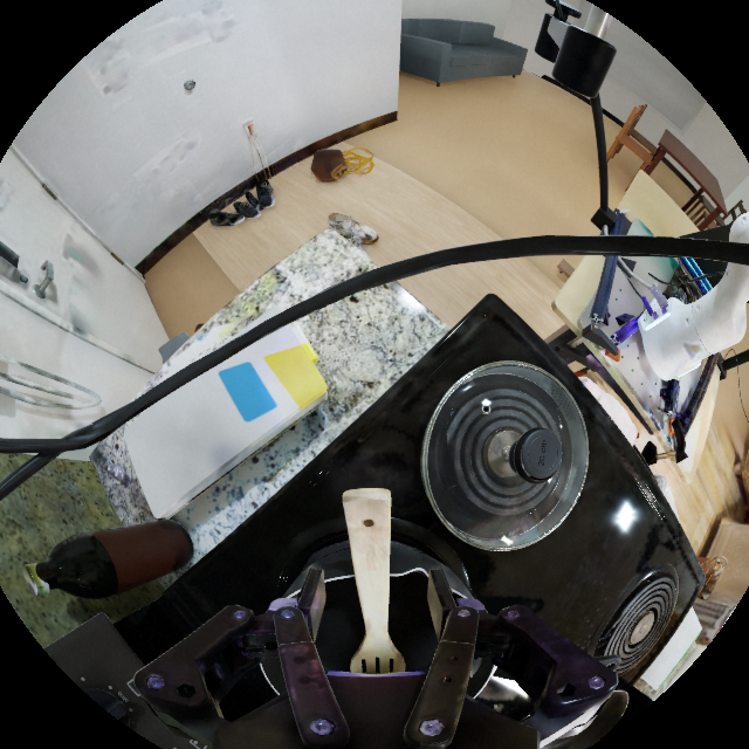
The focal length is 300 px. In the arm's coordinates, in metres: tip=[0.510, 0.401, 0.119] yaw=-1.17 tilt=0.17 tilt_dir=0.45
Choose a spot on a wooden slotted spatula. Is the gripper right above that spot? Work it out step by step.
Wooden slotted spatula: at (365, 522)
Spot straight below the gripper: (375, 559)
Offset right in the image ≈ -0.006 m
Offset up in the image ≈ 0.030 m
Image right, in the arm's axes = (cos(yaw), sin(yaw)) = (cos(-1.17), sin(-1.17)) = (0.390, -0.921)
Image up, in the arm's axes = (-sin(yaw), cos(yaw)) = (0.921, 0.390)
Move = offset right × image right + offset up × image up = -0.006 × (0.390, -0.921) + 0.030 × (0.921, 0.390) = (0.025, 0.017) m
Target = tip + move = (0.510, 0.401) + (0.025, 0.017) = (0.535, 0.418) m
Length of the move = √(0.025² + 0.017²) = 0.030 m
Lined up (within 0.02 m)? 0.030 ≥ 0.02, so no
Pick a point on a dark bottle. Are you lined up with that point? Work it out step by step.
Dark bottle: at (100, 551)
Spot straight below the gripper: (375, 559)
Offset right in the image ≈ -0.280 m
Offset up in the image ≈ -0.058 m, ignoring height (the point only appears above the landing spot because of the viewpoint)
Image right, in the arm's axes = (cos(yaw), sin(yaw)) = (cos(-1.17), sin(-1.17)) = (0.390, -0.921)
Image up, in the arm's axes = (-sin(yaw), cos(yaw)) = (0.921, 0.390)
Move = offset right × image right + offset up × image up = -0.280 × (0.390, -0.921) + (-0.058) × (0.921, 0.390) = (-0.163, 0.235) m
Target = tip + move = (0.510, 0.401) + (-0.163, 0.235) = (0.347, 0.636) m
Length of the move = √((-0.163)² + 0.235²) = 0.286 m
Lined up (within 0.02 m)? 0.286 ≥ 0.02, so no
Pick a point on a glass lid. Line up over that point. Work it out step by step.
Glass lid: at (519, 487)
Spot straight below the gripper: (375, 559)
Offset right in the image ≈ 0.139 m
Offset up in the image ≈ 0.032 m
Image right, in the arm's axes = (cos(yaw), sin(yaw)) = (cos(-1.17), sin(-1.17)) = (0.390, -0.921)
Image up, in the arm's axes = (-sin(yaw), cos(yaw)) = (0.921, 0.390)
Move = offset right × image right + offset up × image up = 0.139 × (0.390, -0.921) + 0.032 × (0.921, 0.390) = (0.084, -0.116) m
Target = tip + move = (0.510, 0.401) + (0.084, -0.116) = (0.594, 0.285) m
Length of the move = √(0.084² + (-0.116)²) = 0.143 m
Lined up to begin with (within 0.02 m)? 0.143 ≥ 0.02, so no
